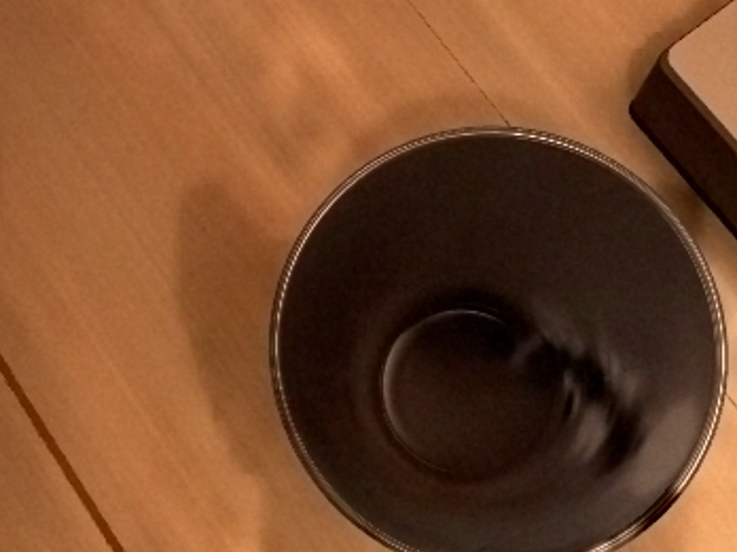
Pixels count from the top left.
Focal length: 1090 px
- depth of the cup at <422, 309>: 28 centimetres.
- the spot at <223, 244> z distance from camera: 29 centimetres.
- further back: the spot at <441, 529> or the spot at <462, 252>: The spot at <462, 252>.
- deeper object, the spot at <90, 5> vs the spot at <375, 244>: The spot at <90, 5>.
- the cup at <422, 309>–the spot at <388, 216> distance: 8 centimetres.
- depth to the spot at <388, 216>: 21 centimetres.
